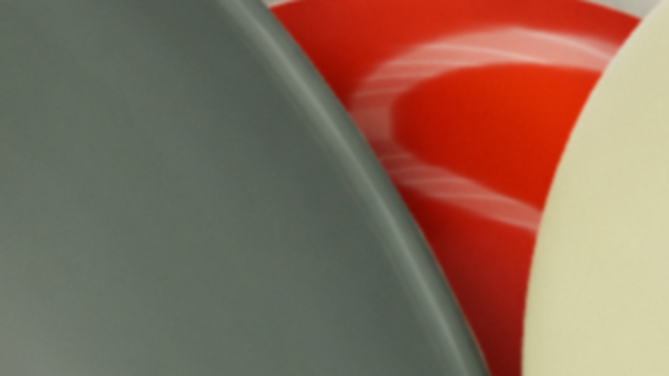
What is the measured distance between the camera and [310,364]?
0.288 m

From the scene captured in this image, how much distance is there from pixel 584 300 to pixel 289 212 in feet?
0.163

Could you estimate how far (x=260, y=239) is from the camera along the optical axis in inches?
11.39

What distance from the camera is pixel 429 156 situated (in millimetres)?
313

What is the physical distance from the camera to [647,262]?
234mm

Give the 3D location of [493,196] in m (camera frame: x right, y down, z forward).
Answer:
(0.014, 0.001, 0.312)

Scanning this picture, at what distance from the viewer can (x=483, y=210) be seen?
312mm

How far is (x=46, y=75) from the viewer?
30.1 cm

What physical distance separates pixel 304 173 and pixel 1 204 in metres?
0.035

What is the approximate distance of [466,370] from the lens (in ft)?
0.862

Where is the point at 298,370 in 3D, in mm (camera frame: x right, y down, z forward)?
(-3, 15, 289)

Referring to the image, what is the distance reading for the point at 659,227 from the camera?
234mm

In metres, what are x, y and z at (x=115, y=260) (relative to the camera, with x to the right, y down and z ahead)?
(-0.019, 0.006, 0.299)

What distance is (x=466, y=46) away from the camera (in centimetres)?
31.0
